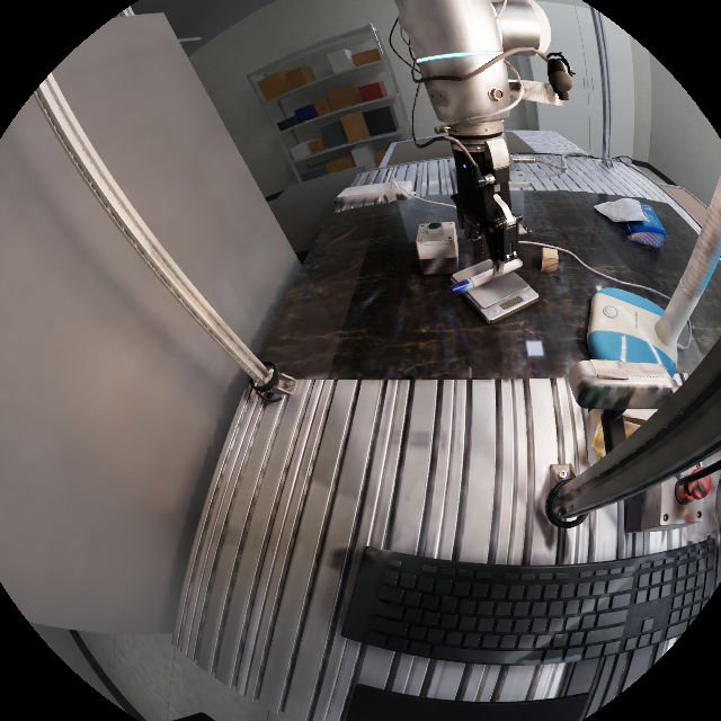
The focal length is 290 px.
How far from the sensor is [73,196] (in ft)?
0.782

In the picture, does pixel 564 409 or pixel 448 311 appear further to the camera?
pixel 448 311

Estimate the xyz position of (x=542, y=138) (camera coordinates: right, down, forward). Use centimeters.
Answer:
(110.9, -135.6, 116.0)

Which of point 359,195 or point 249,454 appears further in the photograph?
point 359,195

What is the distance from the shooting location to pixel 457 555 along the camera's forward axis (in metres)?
0.263

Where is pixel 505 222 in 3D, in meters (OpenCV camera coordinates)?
(0.183, -0.175, 0.309)

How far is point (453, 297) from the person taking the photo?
0.470 m

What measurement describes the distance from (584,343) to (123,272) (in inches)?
28.87

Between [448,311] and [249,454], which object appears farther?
[448,311]

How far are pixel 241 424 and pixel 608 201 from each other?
1039 millimetres

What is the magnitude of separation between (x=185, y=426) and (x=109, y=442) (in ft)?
0.543

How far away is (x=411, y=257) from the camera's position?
22.51 inches

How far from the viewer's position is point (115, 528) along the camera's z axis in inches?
11.92

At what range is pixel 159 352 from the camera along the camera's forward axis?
1.432 feet

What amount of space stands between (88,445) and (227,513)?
246mm

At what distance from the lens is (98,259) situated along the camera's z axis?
30.8 centimetres

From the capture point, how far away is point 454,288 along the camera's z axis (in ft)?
1.423
